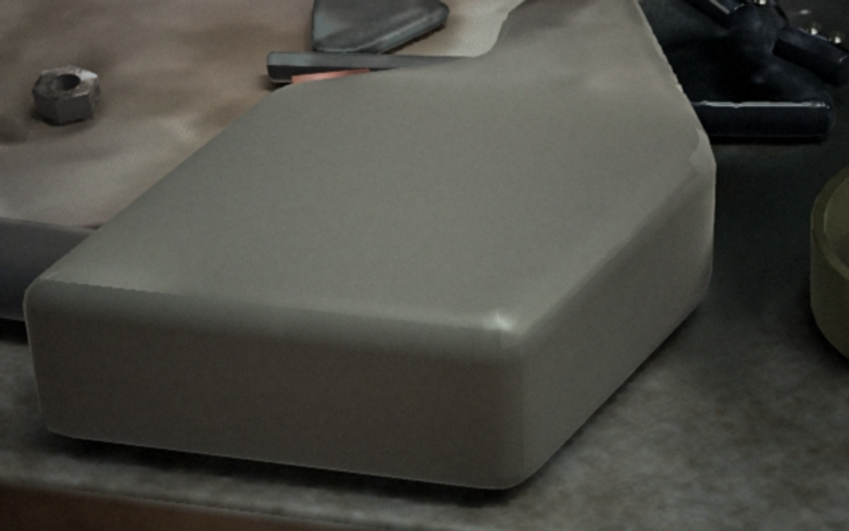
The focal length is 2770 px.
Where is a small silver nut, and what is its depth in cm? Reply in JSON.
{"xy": [55, 88], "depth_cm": 67.8}
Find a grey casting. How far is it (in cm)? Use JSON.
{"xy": [271, 312], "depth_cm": 54.4}
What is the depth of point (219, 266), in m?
0.553
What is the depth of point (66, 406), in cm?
56.9
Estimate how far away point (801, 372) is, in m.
0.590
